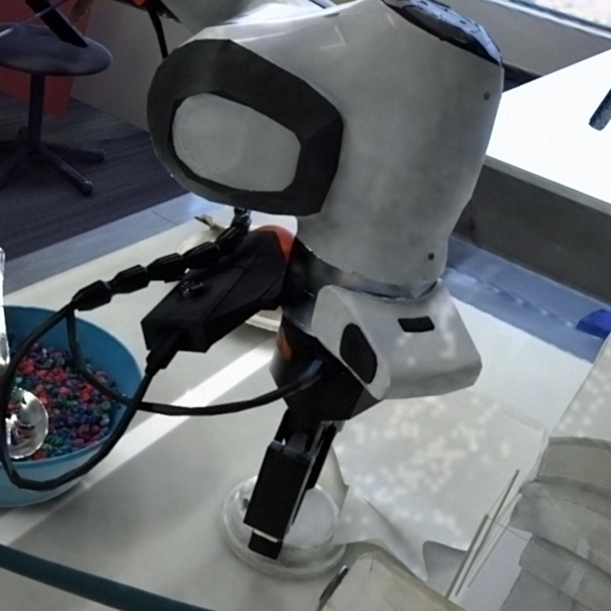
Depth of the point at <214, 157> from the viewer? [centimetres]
41.2 cm.
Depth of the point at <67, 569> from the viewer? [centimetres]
28.6 cm.
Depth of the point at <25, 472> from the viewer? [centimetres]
49.1 cm.
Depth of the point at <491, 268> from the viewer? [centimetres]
146.1 cm.
